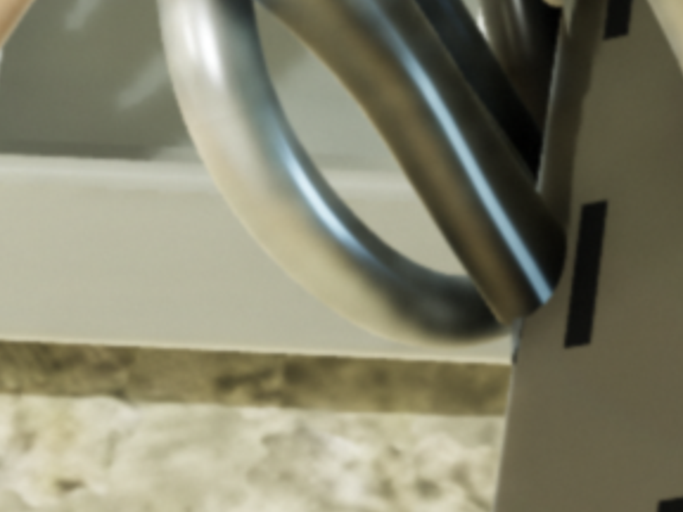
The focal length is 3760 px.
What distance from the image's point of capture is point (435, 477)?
620 millimetres

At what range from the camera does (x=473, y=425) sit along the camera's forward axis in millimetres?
627

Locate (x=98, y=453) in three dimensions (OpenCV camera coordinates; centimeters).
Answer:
(-4.0, 3.3, 62.2)

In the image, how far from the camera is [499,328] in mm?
436

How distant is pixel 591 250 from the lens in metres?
0.428

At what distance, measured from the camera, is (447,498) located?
61.7 cm

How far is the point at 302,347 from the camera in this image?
0.569 metres

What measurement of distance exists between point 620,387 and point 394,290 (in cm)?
2.7

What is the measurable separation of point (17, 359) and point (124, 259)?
87 millimetres

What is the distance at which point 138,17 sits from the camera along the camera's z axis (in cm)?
58.2

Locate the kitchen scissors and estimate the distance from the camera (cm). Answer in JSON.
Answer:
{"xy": [281, 202], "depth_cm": 40.2}

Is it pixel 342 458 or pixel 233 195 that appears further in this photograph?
pixel 342 458

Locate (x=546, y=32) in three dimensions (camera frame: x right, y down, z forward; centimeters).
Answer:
(2.6, -2.8, 47.1)

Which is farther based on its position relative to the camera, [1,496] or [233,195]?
[1,496]

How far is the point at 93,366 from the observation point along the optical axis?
63.4 cm

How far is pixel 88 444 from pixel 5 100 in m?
0.064

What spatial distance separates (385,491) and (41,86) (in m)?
0.089
